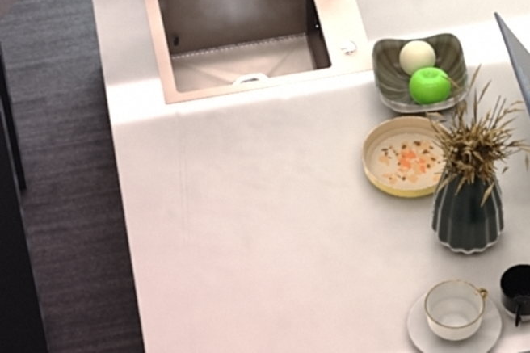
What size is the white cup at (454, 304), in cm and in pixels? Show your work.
Real size ≈ 10.7 cm
Edge pixels: (445, 338), (461, 281)
Size in pixels = sqrt((461 - 445)^2 + (338 - 281)^2) = 59 px
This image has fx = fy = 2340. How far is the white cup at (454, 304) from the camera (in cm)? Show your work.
Distance = focal length * real size / size in pixels = 2340 * 10.7 / 59 = 424.4 cm
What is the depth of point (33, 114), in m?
5.54
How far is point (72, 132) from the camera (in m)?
5.50
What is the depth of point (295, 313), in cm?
414.4
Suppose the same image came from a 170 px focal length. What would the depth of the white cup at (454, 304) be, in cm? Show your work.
Distance = focal length * real size / size in pixels = 170 * 10.7 / 59 = 30.8 cm
